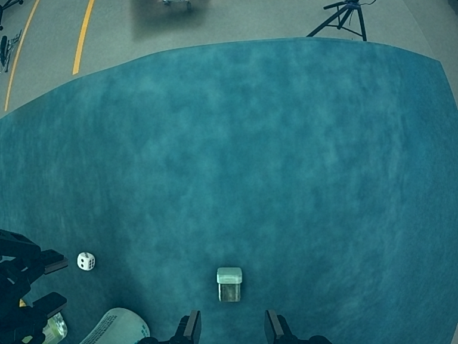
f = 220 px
> Could you estimate how far the white die at (83, 258) is from the fingertips of the gripper?
190 mm
> What's the forward offset of the spot at pixel (121, 295) from the fingertips along the tool axis?
79 mm
> Move the end effector until it points at the spot at pixel (183, 63) — how far in each direction, sideways and vertical?
59 mm left; 260 mm up
> How far is the spot at pixel (121, 295) displaced sideways from the gripper fingers?
138 mm left
> Tool tip moves 150 mm along its heading. Still short of the spot at pixel (332, 80) afterwards?
No
> gripper to the spot at pixel (332, 80): go left or go right?
Right
> End effector frame, image vertical: up or down toward the spot at pixel (332, 80)?
Up
